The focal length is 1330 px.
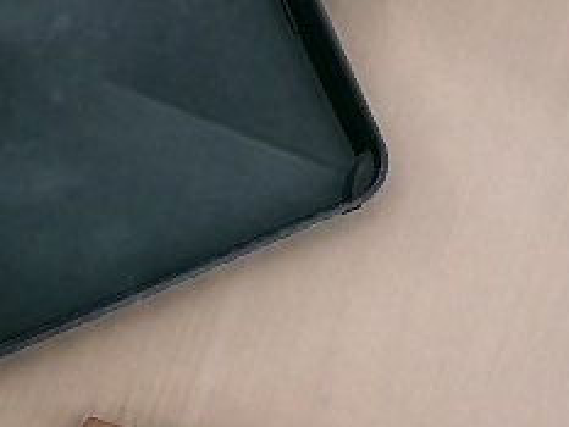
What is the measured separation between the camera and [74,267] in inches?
23.55

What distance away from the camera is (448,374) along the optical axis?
59.1cm

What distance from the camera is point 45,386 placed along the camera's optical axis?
23.49 inches

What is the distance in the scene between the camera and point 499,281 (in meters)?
0.595

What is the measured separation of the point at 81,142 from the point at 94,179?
18 millimetres

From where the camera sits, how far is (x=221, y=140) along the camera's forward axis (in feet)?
1.977

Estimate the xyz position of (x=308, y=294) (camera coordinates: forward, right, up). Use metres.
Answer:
(0.598, 0.011, -0.036)

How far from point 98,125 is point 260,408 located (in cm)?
14.8

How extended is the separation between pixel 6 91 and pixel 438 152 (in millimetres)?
199

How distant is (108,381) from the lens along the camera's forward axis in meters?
0.596

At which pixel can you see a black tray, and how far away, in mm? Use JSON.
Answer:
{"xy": [196, 91], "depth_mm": 606}

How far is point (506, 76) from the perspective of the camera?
60.6 cm

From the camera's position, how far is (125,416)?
0.594 m

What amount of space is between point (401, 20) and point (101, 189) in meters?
0.155

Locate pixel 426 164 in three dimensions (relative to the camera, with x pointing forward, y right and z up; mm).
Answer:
(603, 63, 22)
